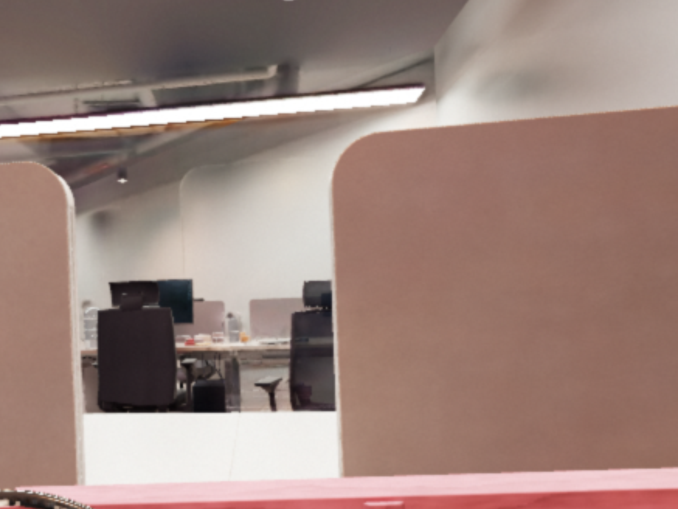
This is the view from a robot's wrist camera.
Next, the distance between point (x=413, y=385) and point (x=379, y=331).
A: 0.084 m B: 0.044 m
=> B: 0.044 m
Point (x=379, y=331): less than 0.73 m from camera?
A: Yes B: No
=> A: Yes
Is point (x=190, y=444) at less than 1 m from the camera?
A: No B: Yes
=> B: Yes
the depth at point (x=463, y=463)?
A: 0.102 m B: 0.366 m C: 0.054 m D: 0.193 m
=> B: 0.366 m
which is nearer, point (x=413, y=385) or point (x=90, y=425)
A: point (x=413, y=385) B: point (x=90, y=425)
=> A: point (x=413, y=385)
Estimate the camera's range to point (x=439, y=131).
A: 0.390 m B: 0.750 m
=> A: 0.390 m
